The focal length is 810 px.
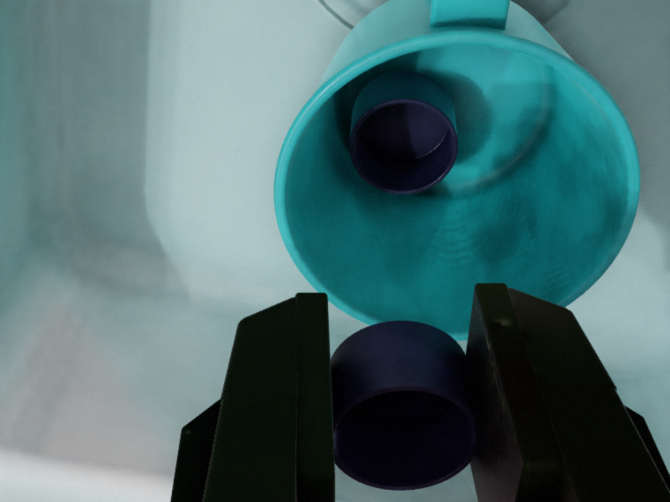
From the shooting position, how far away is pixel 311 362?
4.07 inches

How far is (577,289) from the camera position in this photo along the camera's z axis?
146mm

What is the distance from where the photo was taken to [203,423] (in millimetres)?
105

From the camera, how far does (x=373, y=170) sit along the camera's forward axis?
0.564 ft

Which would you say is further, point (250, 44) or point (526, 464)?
point (250, 44)

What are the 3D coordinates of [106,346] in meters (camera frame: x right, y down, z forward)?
(-0.053, 0.022, 0.189)

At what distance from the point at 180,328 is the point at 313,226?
2.37 inches

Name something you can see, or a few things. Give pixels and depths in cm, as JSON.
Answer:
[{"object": "small dark purple cap", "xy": [392, 417], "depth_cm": 13.0}]

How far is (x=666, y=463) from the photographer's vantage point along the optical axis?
0.191 metres

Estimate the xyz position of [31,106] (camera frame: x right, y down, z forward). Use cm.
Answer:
(-6.6, -3.2, 17.6)

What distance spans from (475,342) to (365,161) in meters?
0.066

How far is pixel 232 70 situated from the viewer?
0.576 feet

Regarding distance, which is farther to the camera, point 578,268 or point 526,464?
point 578,268

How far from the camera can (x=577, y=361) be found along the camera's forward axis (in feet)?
0.333

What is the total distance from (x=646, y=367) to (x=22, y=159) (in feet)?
0.535

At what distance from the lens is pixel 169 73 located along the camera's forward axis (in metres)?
0.176

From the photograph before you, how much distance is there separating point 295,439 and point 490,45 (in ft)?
0.215
